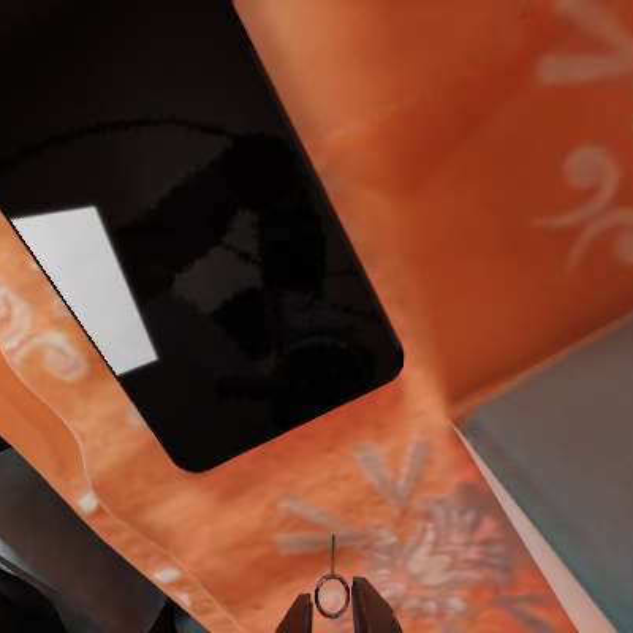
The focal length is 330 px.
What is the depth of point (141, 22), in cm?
7.2
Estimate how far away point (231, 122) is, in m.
0.08
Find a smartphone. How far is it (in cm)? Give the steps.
Pixel: (70, 136)
Opposite edges: (31, 254), (275, 87)
Span in the image = √((275 - 31)² + (254 - 87)²) = 296 px
Physical span ≈ 7.1 cm
Depth = focal length × physical span / span in the image = 330 × 7.1 / 296 = 7.9 cm
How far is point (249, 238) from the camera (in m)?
0.08
